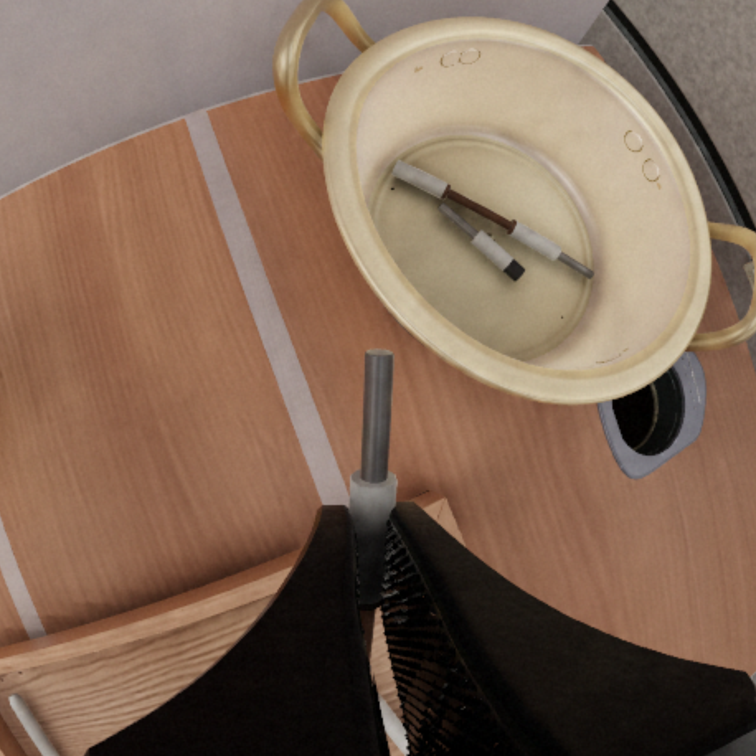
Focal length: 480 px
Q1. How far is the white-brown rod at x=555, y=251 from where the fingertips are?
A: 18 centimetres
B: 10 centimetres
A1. A

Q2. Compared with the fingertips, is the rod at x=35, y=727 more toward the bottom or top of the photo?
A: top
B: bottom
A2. B

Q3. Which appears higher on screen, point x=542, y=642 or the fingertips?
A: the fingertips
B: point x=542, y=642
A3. A

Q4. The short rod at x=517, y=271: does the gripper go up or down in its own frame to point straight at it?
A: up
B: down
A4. A

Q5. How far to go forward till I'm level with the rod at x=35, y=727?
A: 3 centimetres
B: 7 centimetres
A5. A

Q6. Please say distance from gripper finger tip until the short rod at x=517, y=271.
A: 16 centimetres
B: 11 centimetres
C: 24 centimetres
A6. A

